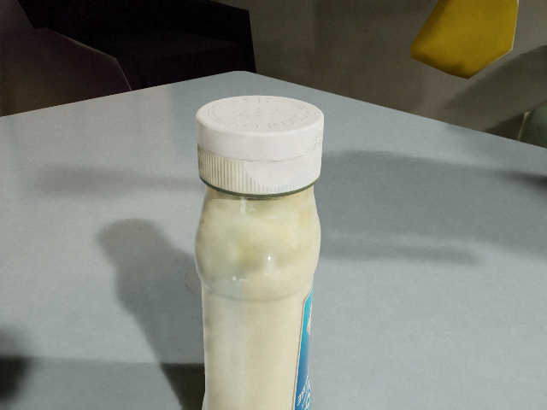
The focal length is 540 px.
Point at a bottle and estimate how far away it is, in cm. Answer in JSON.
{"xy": [277, 267], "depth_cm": 16.2}
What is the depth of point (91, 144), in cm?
52.2
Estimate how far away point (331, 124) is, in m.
0.595
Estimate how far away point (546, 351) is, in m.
0.273
